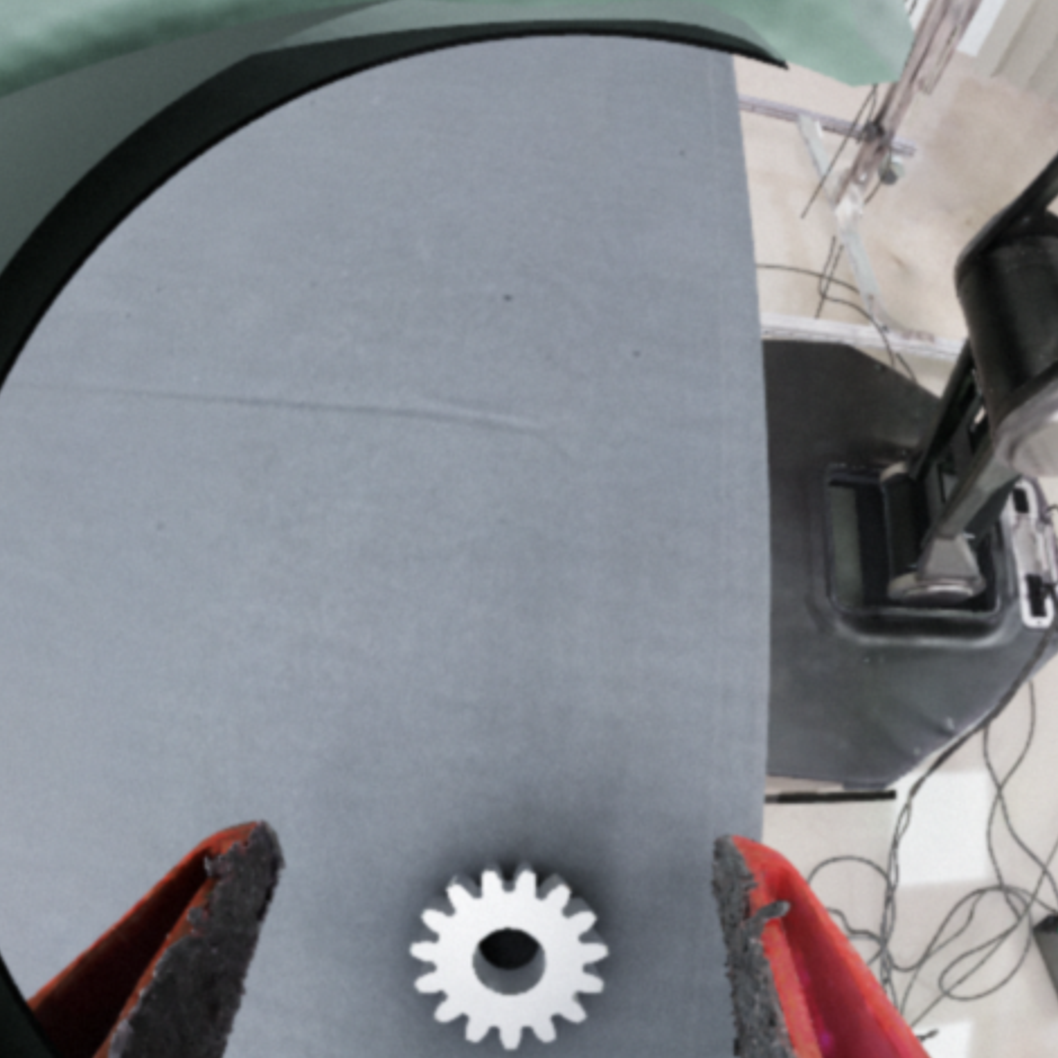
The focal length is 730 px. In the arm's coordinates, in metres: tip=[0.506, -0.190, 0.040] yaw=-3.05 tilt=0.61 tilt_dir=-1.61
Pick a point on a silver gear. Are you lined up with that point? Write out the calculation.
Silver gear: pixel (494, 984)
Spot straight below the gripper: (500, 847)
Error right in the image ≈ -0.001 m
Error up in the image ≈ -0.031 m
Image right, in the arm's axes = (cos(yaw), sin(yaw)) = (cos(-3.05), sin(-3.05)) = (-0.996, -0.091)
Image up, in the arm's axes = (-sin(yaw), cos(yaw)) = (0.091, -0.996)
Move = error right × image right + error up × image up = -0.001 × (-0.996, -0.091) + (-0.031) × (0.091, -0.996) = (-0.002, 0.031) m
Goal = tip + move = (0.506, -0.190) + (-0.002, 0.031) = (0.504, -0.159) m
Length of the move = √((-0.002)² + 0.031²) = 0.031 m
Lined up (within 0.02 m)? 0.031 ≥ 0.02, so no
